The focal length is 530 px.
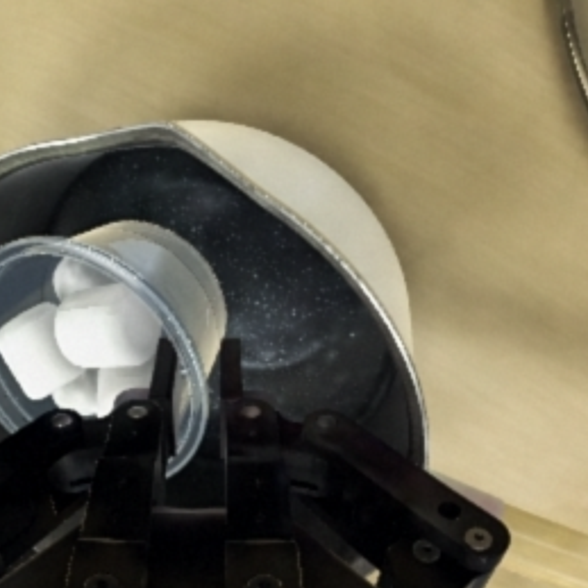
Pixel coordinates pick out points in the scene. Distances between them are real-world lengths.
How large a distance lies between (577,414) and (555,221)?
0.282 ft

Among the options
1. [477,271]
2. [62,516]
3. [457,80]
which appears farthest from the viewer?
[477,271]

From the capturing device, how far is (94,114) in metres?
0.19

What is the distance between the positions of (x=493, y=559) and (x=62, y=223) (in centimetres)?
19.6

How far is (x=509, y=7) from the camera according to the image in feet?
0.50

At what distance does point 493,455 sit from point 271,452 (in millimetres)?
145

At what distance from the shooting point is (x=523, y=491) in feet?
0.74

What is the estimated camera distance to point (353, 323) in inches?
7.98

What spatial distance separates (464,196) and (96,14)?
0.15m

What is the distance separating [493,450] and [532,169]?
120mm

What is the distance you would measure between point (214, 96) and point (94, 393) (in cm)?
11.6

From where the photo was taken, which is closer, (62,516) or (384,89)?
(62,516)

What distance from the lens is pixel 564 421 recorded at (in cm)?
20.7

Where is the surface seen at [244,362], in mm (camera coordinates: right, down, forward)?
(-20, 28, 218)

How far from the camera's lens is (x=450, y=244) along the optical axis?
18.8cm

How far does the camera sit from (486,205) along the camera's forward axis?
0.18 meters

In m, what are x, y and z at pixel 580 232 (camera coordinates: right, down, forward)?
(0.106, -0.021, 0.177)

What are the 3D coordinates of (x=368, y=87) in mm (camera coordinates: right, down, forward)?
(27, -69, 171)

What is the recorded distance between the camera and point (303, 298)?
20.2cm

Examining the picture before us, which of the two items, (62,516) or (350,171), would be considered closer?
(62,516)

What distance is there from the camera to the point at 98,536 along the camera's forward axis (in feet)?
0.28

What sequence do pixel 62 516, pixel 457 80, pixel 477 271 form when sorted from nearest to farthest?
1. pixel 62 516
2. pixel 457 80
3. pixel 477 271
